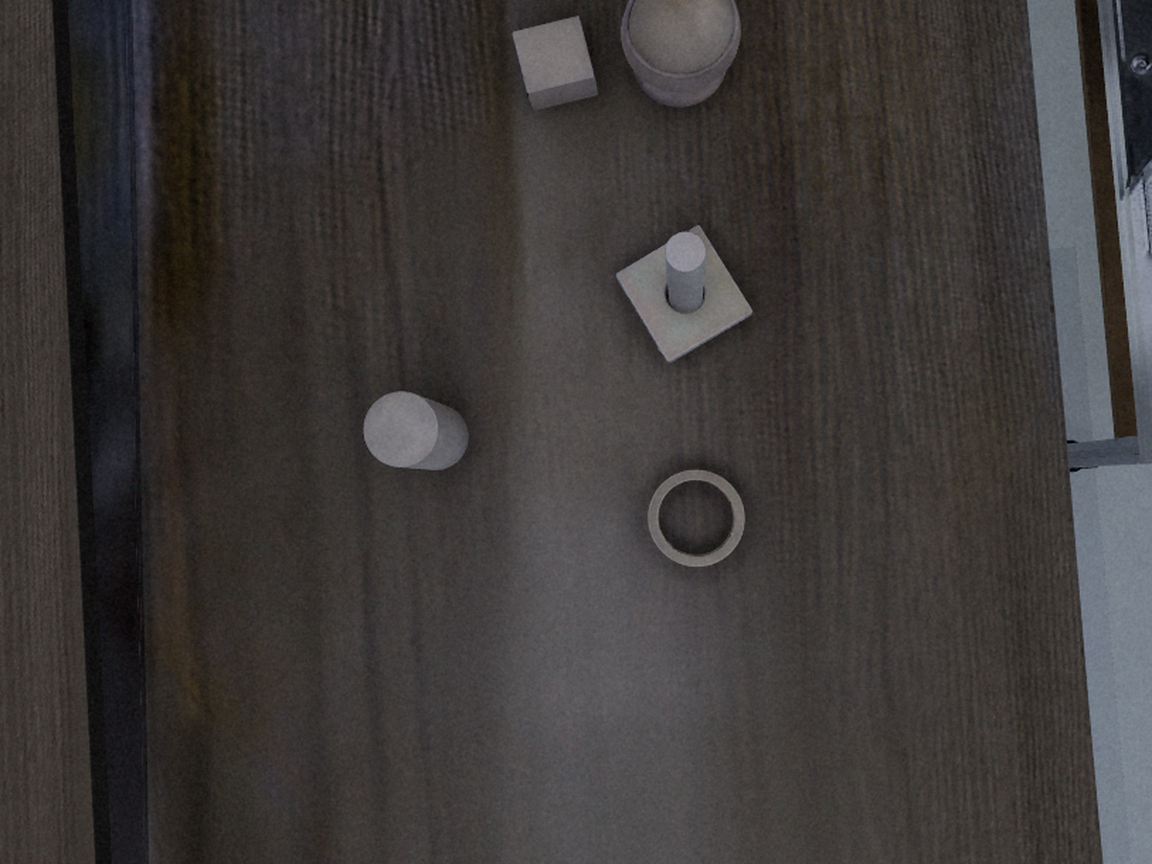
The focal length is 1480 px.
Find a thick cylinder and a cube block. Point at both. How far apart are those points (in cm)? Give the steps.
Thick cylinder: at (397, 418), depth ≈ 56.9 cm
Cube block: at (558, 77), depth ≈ 63.8 cm
Gap in the image plane ≈ 15.7 cm
Depth gap = 63.8 − 56.9 = 6.9 cm
Distance = √(gap in the image plane² + depth gap²) = √(15.7² + 6.9²) = 17.1 cm
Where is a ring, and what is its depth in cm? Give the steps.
Location: (703, 561)
Opposite edges: (647, 518), (745, 518)
Apparent span = 745 − 647 = 98 px
Actual span ≈ 4.1 cm
Depth = focal length × actual span / apparent span = 1480 × 4.1 / 98 = 61.9 cm
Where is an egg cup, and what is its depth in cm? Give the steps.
Location: (676, 95)
Opposite edges: (625, 8), (732, 62)
Apparent span = √((732 − 625)² + (62 − 8)²) = 120 px
Actual span ≈ 4.9 cm
Depth = focal length × actual span / apparent span = 1480 × 4.9 / 120 = 60.4 cm
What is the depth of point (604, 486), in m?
0.65
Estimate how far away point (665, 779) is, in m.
0.64
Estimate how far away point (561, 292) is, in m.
0.66
